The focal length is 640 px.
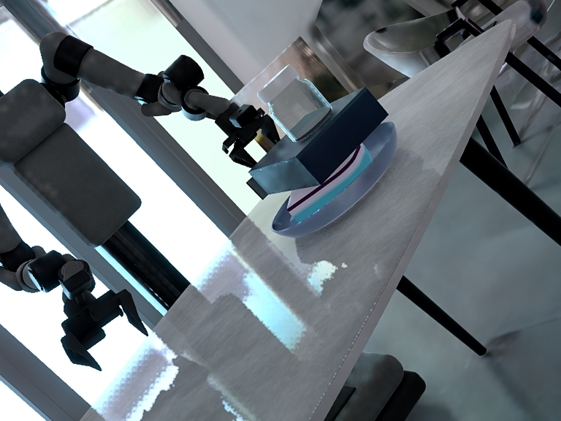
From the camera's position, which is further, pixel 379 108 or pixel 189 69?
pixel 189 69

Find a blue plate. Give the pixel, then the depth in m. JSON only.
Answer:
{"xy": [384, 149], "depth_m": 0.898}

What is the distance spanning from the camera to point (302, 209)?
3.253 ft

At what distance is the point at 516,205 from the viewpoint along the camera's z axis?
1.105m

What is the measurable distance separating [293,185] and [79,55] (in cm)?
77.1

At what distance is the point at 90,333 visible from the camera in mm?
1093

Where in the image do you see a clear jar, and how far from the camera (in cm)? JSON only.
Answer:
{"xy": [291, 114], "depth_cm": 92.6}

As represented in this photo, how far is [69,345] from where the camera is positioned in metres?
1.027

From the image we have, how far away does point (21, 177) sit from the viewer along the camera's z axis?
5.082ft

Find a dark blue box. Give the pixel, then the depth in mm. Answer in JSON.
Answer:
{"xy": [298, 167], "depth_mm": 917}

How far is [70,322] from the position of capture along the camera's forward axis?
1.063 meters

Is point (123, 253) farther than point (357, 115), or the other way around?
point (123, 253)

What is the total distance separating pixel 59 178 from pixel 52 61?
0.909ft

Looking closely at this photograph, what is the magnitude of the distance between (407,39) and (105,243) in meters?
1.435

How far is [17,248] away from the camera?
4.591ft

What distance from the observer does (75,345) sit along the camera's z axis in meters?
1.028

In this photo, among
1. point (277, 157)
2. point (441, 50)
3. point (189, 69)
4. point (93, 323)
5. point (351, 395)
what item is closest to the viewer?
point (277, 157)

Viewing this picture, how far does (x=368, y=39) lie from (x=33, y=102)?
4.228 ft

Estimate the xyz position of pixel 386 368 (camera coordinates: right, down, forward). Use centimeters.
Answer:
(28.0, 41.6, 167.9)

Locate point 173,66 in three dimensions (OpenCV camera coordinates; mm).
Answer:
(-206, -278, 1228)
